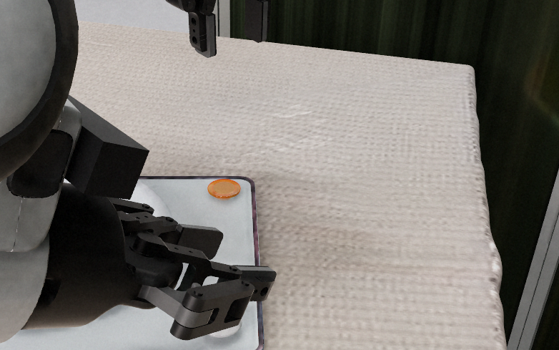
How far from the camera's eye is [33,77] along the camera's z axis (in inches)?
8.59

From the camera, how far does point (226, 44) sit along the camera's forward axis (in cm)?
96.6

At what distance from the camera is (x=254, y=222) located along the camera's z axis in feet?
2.074

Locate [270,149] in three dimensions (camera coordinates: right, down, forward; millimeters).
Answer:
(-9, -26, 749)

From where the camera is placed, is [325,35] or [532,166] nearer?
[532,166]

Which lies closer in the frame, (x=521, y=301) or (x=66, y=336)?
(x=66, y=336)

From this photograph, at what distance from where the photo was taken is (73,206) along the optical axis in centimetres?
36.3

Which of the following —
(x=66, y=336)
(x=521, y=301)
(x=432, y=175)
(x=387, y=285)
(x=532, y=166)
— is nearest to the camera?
(x=66, y=336)

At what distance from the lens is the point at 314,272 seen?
1.933 feet

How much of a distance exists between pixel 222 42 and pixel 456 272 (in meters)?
0.502

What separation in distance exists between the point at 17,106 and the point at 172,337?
33.1cm

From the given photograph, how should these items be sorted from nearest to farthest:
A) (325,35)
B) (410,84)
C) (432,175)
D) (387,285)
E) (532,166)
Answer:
(387,285) < (432,175) < (410,84) < (532,166) < (325,35)

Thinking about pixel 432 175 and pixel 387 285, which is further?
pixel 432 175

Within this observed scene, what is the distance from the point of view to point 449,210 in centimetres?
66.8

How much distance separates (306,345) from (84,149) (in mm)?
255

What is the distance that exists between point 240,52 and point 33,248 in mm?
648

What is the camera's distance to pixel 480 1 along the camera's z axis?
1.024 m

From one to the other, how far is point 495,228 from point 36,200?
0.922m

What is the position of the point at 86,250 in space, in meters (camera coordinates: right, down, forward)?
(-0.092, 0.036, 0.358)

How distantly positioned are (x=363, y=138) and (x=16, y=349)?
0.409 meters

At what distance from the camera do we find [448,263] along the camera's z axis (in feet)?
1.981

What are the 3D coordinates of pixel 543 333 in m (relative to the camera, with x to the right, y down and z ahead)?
(0.395, 0.236, 1.054)

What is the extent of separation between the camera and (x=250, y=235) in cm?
62.0
